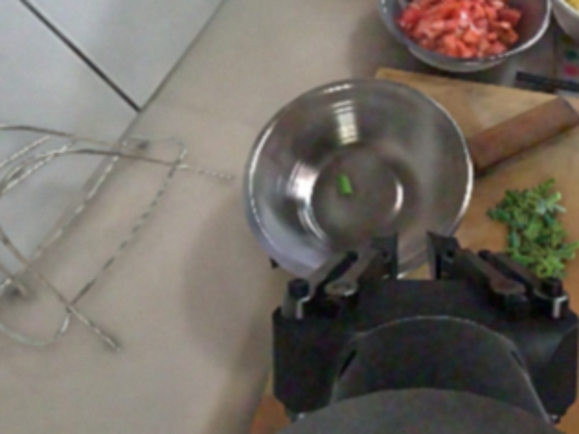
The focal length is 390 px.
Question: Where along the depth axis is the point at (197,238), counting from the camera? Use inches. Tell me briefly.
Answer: I'd say 15.6 inches.

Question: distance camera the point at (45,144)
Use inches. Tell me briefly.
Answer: 15.8 inches or so.

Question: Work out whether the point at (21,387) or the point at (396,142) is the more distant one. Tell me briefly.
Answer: Farther: the point at (21,387)

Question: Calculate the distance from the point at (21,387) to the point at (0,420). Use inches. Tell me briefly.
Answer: roughly 0.8 inches

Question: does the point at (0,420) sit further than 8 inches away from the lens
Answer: yes

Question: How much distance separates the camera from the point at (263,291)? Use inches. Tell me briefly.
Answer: The camera is 14.3 inches from the point at (263,291).

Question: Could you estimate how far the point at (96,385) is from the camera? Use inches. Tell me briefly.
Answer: Looks like 14.9 inches.

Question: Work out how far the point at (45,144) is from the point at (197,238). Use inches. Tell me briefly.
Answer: I get 5.9 inches.

